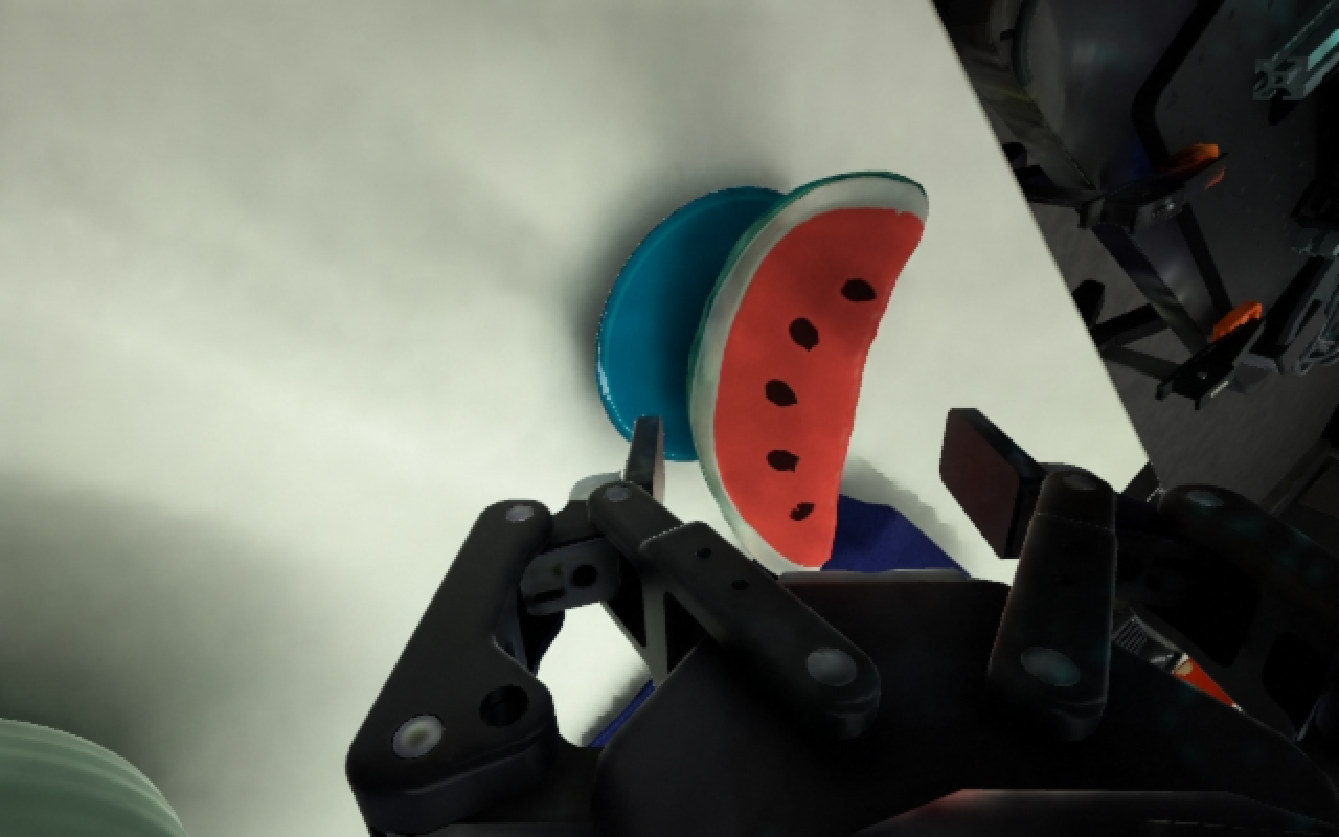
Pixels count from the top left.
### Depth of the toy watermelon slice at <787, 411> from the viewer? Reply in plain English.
From the viewpoint of this photo, the toy watermelon slice at <787, 411> is 17.8 centimetres away.

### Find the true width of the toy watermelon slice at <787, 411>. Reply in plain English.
The width of the toy watermelon slice at <787, 411> is 5.1 centimetres.

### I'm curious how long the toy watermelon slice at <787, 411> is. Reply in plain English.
In the real world, the longest dimension of the toy watermelon slice at <787, 411> is about 11.7 centimetres.

